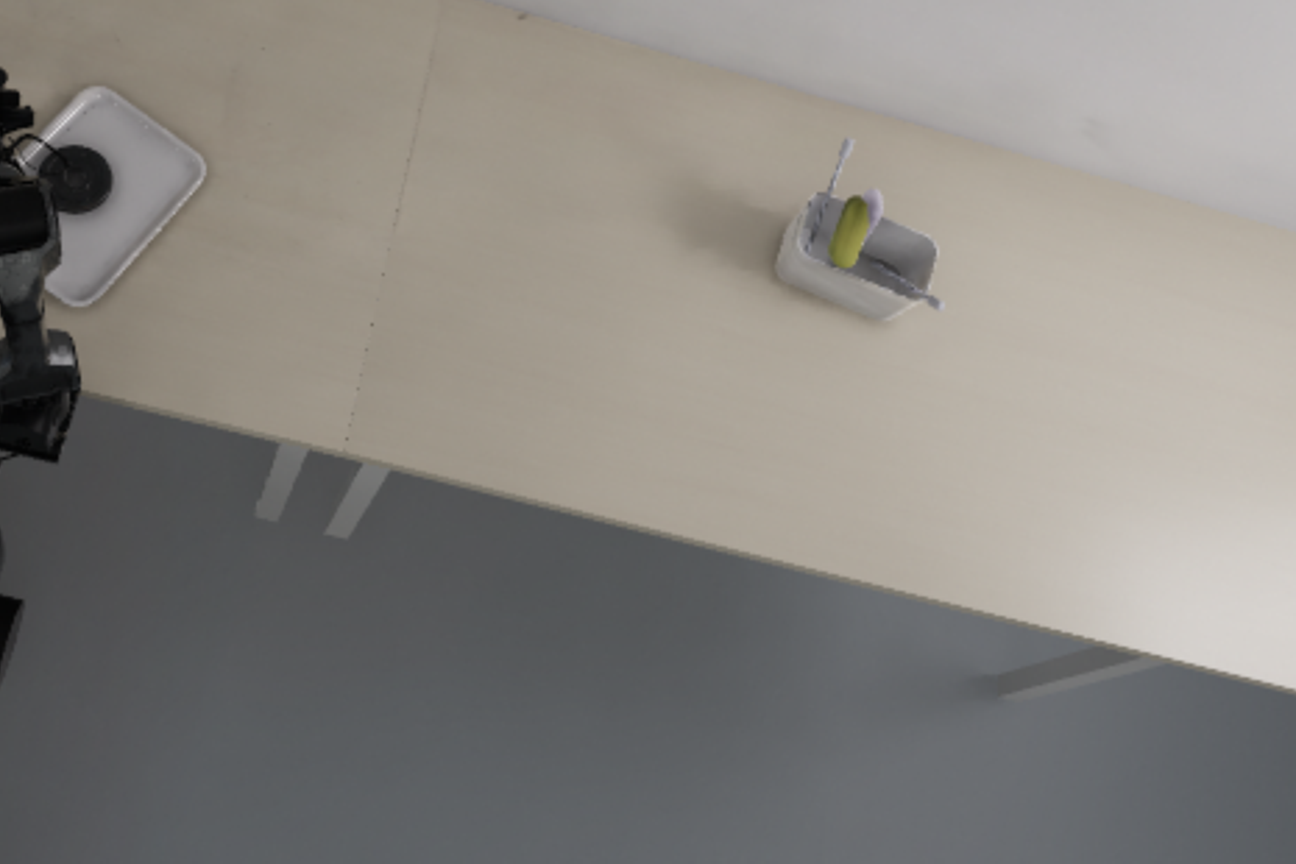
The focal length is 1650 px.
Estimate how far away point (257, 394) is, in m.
2.06
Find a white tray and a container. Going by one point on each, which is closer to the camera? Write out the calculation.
White tray: pixel (98, 241), depth ≈ 208.2 cm
Container: pixel (865, 268), depth ≈ 232.1 cm
Comparison: 208.2 < 232.1
Closer: white tray
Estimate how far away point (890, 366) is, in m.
2.27
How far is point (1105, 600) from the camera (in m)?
2.22
